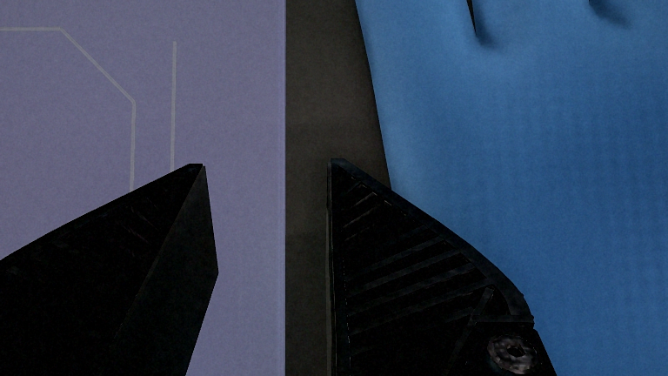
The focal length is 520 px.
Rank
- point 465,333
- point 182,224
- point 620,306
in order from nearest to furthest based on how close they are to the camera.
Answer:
point 465,333, point 182,224, point 620,306

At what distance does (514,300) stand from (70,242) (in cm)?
6.5

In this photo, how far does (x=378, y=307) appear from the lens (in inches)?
2.55

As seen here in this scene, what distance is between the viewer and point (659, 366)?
0.364 ft

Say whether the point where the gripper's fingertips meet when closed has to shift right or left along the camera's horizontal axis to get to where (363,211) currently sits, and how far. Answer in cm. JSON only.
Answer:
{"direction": "right", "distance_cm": 1.8}

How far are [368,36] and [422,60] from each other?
0.050ft

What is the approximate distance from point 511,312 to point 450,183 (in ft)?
0.180

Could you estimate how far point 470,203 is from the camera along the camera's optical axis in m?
0.114

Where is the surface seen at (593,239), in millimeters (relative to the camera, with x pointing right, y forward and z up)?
(57, 113, -11)

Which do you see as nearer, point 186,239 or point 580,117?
point 186,239

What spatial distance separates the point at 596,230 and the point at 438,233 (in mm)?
55

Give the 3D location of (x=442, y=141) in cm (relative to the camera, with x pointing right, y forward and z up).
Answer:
(2.4, 11.6, 1.0)

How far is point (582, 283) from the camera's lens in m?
0.112

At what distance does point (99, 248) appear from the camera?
0.075m

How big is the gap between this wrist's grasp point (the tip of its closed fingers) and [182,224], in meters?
0.023

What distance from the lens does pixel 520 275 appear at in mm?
112

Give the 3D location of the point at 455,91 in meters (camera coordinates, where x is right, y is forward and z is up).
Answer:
(0.027, 0.116, 0.021)

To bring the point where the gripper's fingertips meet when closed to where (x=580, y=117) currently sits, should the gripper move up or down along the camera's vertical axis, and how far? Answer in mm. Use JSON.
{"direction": "up", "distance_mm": 22}

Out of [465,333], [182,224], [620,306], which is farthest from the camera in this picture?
[620,306]

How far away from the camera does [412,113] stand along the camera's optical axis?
0.119 meters

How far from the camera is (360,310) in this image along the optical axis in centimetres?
6.4

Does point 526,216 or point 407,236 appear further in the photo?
point 526,216

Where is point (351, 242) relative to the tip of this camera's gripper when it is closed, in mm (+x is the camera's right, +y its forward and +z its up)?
(16, -29, -1)

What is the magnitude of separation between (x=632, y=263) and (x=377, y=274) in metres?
0.072

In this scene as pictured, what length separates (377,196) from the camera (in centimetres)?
8.8

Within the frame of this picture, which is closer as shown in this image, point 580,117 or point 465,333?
point 465,333
